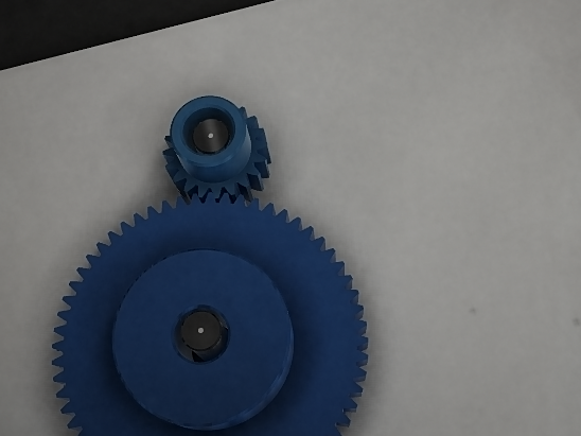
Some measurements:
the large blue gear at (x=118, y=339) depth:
16.4 cm
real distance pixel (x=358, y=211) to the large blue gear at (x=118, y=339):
5.9 cm
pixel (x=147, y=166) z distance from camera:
19.6 cm
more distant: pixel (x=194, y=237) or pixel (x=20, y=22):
pixel (x=20, y=22)
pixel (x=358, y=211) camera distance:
19.0 cm
